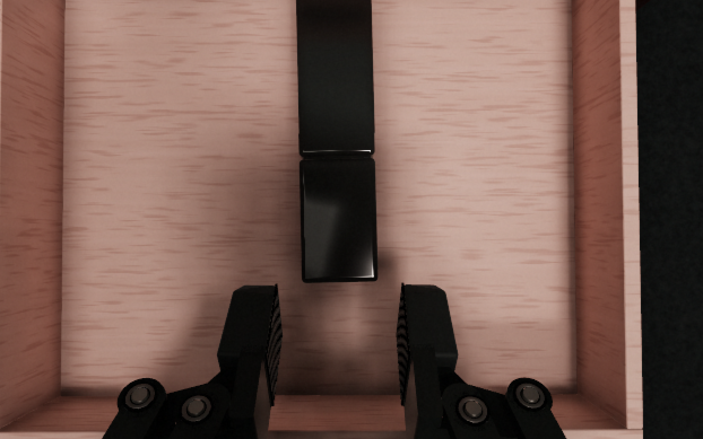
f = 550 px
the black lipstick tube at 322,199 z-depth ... 0.14m
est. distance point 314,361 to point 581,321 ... 0.08m
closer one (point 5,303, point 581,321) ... point 5,303
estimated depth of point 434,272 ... 0.16m
